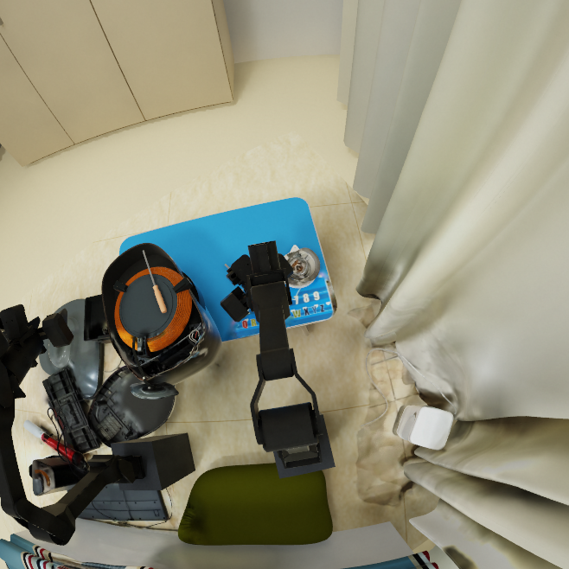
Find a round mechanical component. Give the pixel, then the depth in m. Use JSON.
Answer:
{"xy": [298, 272], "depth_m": 0.815}

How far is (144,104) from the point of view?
4.585 feet

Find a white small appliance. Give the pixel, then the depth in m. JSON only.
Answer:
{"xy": [431, 436], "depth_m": 0.701}

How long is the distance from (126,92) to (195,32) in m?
0.52

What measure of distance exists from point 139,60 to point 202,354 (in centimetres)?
146.6

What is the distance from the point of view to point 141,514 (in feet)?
2.72

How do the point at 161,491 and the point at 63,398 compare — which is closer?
the point at 161,491

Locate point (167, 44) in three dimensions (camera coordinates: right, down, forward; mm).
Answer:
(-567, -1149, 1091)

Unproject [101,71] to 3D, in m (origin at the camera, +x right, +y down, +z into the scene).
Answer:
(-0.946, -1.092, 1.123)

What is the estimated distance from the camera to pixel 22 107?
1.12 metres

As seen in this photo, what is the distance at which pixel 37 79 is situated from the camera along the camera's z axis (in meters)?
1.01

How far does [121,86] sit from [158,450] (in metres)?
1.68

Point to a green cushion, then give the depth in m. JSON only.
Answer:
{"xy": [262, 506], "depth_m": 0.757}

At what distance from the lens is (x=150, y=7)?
88.1cm

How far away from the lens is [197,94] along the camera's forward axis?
4.646 ft

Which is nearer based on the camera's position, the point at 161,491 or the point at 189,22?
the point at 161,491

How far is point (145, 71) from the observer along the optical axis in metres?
1.20

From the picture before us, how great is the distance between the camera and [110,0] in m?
0.78

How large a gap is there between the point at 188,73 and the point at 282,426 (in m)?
1.64

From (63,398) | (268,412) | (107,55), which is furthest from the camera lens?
(107,55)
